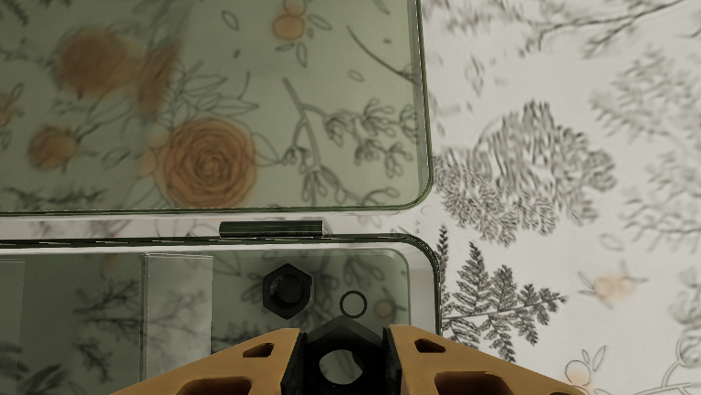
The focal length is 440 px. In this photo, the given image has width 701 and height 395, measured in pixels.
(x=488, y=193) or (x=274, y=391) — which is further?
(x=488, y=193)

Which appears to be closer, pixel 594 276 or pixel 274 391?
pixel 274 391

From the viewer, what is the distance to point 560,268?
17.1 centimetres

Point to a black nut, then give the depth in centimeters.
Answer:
[318, 347], 8.7 centimeters

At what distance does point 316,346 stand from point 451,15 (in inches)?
5.93

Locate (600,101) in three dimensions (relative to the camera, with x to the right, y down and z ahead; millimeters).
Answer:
(101, -39, 179)

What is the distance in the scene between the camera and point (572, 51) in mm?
182

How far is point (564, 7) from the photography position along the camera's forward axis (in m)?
0.18

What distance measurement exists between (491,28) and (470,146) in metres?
0.05

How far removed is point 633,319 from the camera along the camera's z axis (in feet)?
0.55

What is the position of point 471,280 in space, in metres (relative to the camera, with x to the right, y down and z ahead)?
(0.046, 0.032, 0.170)

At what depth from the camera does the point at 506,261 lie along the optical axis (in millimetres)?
171

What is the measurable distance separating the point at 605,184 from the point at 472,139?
0.06 metres

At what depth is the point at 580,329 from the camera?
168mm

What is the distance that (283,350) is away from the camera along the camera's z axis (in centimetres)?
7.9

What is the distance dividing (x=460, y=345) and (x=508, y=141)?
0.12m

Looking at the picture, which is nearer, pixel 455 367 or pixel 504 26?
pixel 455 367

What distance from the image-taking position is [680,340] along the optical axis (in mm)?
167
